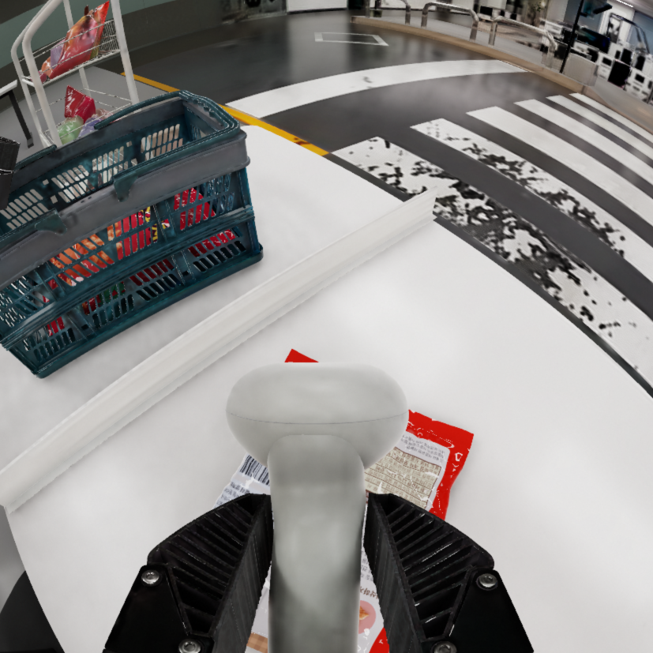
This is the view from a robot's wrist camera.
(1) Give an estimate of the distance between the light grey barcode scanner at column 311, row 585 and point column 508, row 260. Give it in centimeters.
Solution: Roughly 169.2 cm in a straight line.
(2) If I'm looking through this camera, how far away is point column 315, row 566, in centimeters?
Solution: Estimated at 8.9 cm.
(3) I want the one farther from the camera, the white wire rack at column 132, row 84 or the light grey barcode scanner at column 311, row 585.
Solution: I'd go with the white wire rack.
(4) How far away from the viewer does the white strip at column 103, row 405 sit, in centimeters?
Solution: Looks like 27.6 cm.
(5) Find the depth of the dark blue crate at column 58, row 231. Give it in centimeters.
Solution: 24.5 cm, roughly.
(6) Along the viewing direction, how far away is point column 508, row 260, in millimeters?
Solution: I'd estimate 1524 mm.
